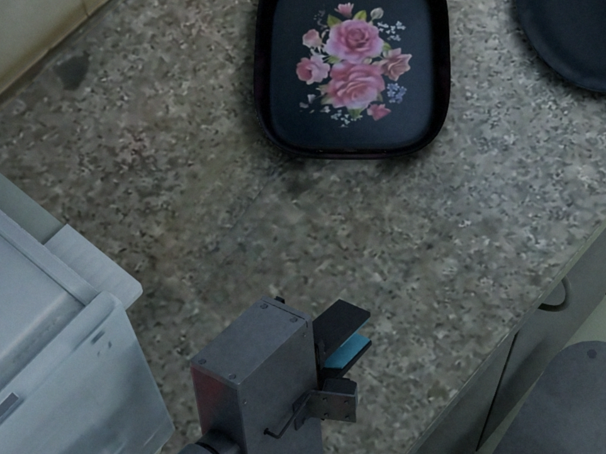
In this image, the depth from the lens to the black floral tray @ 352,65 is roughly 129 centimeters.
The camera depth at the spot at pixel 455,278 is 117 centimeters.
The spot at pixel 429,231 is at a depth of 120 centimeters.
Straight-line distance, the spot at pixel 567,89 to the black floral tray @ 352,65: 23 centimeters.
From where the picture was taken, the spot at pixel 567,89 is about 127 centimeters away.
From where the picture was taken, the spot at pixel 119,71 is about 130 centimeters away.
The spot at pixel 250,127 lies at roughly 126 centimeters from the camera.
